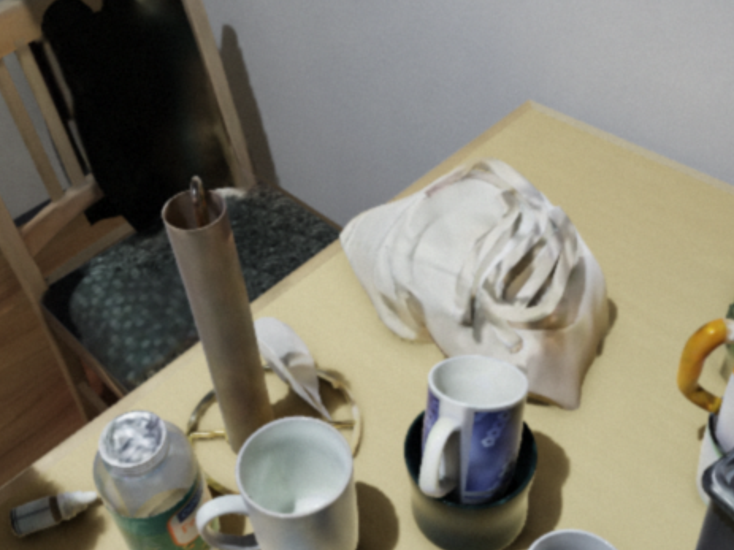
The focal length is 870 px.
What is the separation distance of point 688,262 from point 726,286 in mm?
47

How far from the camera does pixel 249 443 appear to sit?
0.671m

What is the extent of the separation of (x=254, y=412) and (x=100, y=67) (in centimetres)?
87.0

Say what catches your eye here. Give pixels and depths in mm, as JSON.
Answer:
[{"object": "brown tube", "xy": [205, 278], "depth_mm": 627}, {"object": "white curved sheet", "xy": [276, 339], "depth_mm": 835}, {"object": "small bottle", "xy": [24, 523], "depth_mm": 747}, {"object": "cream cloth bag", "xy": [520, 303], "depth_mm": 791}, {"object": "mug", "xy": [295, 522], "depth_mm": 628}]

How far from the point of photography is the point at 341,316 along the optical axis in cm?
92.5

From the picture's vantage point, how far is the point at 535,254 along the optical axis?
80.9cm

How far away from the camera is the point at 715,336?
0.668 meters

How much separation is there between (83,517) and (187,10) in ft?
3.072

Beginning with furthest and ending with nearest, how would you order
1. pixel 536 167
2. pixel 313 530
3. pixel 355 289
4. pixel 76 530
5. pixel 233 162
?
pixel 233 162, pixel 536 167, pixel 355 289, pixel 76 530, pixel 313 530

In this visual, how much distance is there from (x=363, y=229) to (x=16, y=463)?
1.157 meters

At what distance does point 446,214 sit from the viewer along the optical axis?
0.830m

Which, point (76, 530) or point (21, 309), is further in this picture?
point (21, 309)

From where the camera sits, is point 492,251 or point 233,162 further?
point 233,162

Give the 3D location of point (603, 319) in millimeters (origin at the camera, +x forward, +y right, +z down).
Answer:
(869, 234, 44)

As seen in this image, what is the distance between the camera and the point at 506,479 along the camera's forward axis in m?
0.681

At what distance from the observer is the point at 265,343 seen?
0.830 meters

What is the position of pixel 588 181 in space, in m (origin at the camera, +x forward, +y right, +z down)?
(1.055, 0.267, -0.112)

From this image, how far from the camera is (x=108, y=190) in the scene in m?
1.483
